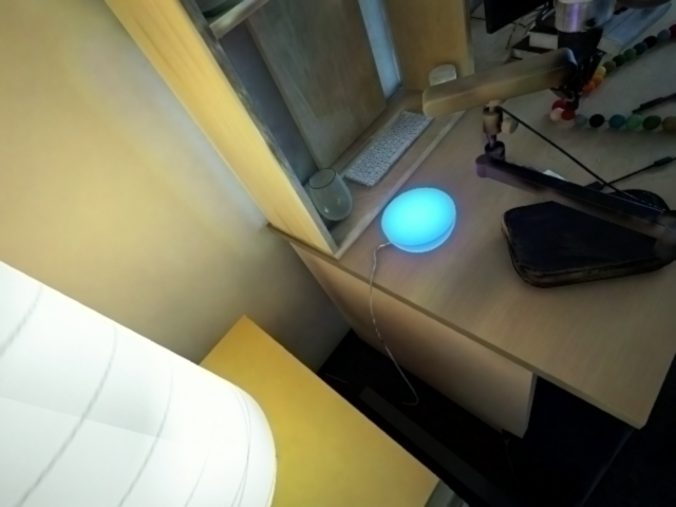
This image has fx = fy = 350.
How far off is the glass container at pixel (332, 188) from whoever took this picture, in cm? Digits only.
76.1
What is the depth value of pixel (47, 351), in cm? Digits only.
25.1
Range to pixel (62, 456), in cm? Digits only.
24.0
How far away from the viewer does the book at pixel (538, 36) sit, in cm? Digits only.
93.2
